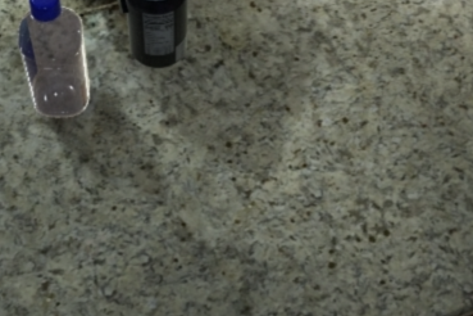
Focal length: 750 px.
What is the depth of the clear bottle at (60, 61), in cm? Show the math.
Physical size: about 6.5 cm
Endpoints: (24, 66), (85, 58)
Apparent size = sqrt((85 - 24)^2 + (66 - 58)^2) = 62 px
Distance = focal length * physical size / apparent size = 750 * 6.5 / 62 = 78.6 cm
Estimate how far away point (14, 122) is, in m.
0.856
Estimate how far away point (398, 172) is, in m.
0.840
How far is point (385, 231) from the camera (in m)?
0.801
